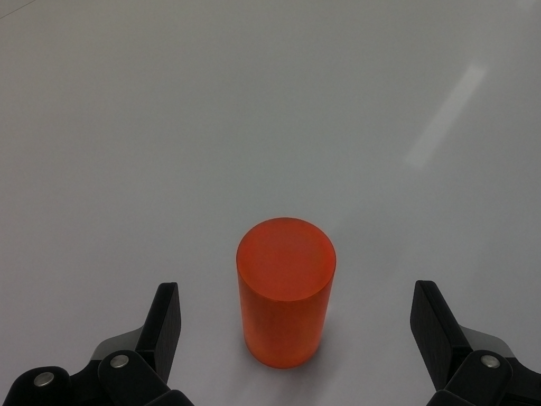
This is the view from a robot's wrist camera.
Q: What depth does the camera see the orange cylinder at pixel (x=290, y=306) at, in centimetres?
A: about 20.1 centimetres
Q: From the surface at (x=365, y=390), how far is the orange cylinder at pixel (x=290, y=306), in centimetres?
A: about 8.8 centimetres
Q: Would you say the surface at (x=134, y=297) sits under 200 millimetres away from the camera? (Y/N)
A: N
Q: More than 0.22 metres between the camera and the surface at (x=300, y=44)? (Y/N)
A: Y
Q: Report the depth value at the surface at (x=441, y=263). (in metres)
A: about 0.304 metres
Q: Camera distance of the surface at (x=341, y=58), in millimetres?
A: about 446 millimetres
